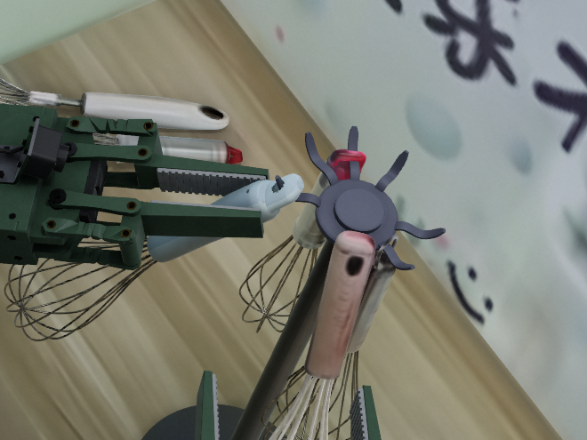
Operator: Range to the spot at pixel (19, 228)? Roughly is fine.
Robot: 1.3 m
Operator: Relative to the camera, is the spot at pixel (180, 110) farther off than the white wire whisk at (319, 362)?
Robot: Yes
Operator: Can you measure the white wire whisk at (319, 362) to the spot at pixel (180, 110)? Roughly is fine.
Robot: 0.5 m
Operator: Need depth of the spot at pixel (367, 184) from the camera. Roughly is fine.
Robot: 1.3 m
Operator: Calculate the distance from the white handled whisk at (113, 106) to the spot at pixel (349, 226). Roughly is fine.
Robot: 0.5 m
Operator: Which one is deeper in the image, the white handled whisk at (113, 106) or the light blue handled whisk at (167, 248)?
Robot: The white handled whisk
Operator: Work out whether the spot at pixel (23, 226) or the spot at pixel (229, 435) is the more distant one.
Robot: The spot at pixel (229, 435)
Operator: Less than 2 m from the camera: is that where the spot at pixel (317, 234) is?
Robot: Yes
